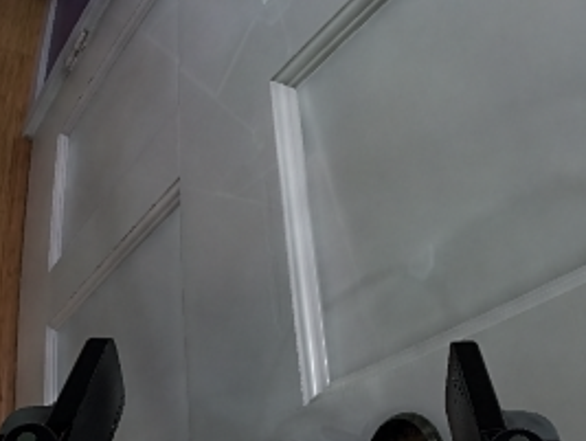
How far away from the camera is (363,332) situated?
1.525ft

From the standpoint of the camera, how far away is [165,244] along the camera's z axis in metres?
0.77

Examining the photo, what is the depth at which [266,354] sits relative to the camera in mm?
527

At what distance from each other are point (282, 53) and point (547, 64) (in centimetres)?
27.7

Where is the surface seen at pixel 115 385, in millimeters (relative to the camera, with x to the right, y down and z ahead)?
(-45, 41, 170)

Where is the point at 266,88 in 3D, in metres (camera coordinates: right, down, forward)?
(-0.023, -0.116, 0.607)

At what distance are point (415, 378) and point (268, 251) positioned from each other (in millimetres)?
196

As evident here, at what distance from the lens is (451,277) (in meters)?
0.41

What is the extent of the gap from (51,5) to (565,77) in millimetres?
1512

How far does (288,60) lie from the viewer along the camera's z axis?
0.58 metres

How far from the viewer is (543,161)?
1.198ft

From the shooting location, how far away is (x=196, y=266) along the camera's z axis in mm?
656

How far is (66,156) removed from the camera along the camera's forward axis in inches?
48.89

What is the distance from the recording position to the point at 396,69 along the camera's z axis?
0.49 m

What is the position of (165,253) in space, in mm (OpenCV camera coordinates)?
(-141, 36, 766)
